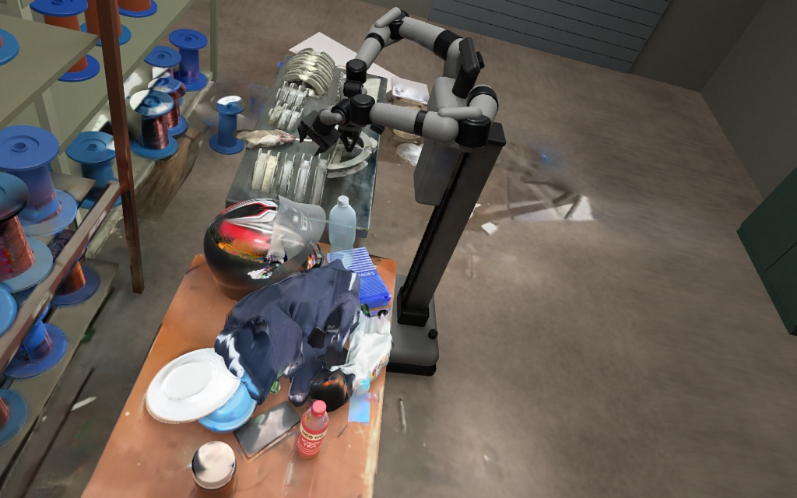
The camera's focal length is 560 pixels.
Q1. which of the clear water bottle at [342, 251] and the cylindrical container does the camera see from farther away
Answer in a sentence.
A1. Of the clear water bottle at [342, 251] and the cylindrical container, the one sitting further away is the clear water bottle.

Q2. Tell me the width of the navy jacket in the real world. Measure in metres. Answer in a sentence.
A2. Width-wise, the navy jacket comes in at 0.26 m.

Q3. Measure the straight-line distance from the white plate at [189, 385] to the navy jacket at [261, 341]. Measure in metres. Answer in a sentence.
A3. The distance of the white plate at [189, 385] from the navy jacket at [261, 341] is about 0.20 m.

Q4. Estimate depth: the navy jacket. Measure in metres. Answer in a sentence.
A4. The navy jacket is at a depth of 1.45 m.

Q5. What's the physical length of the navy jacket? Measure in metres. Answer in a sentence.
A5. The maximum extent of the navy jacket is roughly 0.45 m.

